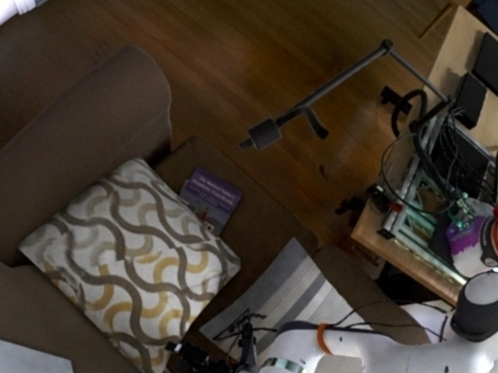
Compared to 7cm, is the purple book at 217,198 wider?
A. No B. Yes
B. Yes
